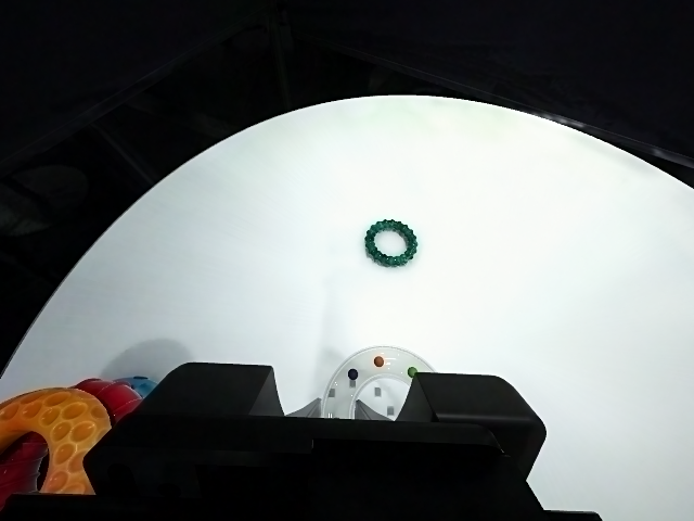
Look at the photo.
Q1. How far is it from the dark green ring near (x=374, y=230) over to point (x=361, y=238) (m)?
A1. 0.019

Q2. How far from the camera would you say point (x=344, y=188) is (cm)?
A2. 32.0

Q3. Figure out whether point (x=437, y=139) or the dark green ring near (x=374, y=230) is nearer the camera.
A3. dark green ring near (x=374, y=230)

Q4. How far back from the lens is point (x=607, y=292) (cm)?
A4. 26.3

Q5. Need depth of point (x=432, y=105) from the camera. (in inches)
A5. 16.7

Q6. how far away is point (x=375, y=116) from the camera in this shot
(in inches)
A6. 15.8

